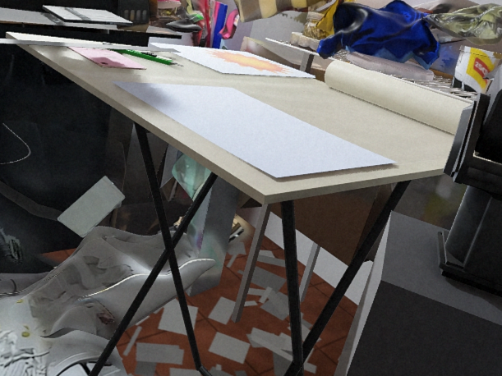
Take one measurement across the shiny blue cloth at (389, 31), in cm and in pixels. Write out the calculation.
Actual size: about 22.0 cm
Edge pixels: (333, 26), (433, 36)
Apparent size = sqrt((433 - 333)^2 + (36 - 26)^2) = 100 px
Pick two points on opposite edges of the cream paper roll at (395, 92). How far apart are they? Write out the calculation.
Actual size: about 5.6 cm
Edge pixels: (390, 109), (400, 81)
Apparent size = sqrt((400 - 390)^2 + (109 - 81)^2) = 30 px
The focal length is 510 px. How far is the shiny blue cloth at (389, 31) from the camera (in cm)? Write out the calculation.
Depth = focal length * actual size / apparent size = 510 * 22.0 / 100 = 112.2 cm
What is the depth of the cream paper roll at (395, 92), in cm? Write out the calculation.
Depth = focal length * actual size / apparent size = 510 * 5.6 / 30 = 95.2 cm
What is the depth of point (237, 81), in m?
0.889
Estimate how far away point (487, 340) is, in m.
0.325
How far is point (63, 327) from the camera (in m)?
1.189
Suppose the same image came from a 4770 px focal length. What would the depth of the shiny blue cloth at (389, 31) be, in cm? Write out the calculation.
Depth = focal length * actual size / apparent size = 4770 * 22.0 / 100 = 1049.4 cm
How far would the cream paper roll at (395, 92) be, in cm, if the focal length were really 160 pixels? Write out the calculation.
Depth = focal length * actual size / apparent size = 160 * 5.6 / 30 = 29.9 cm
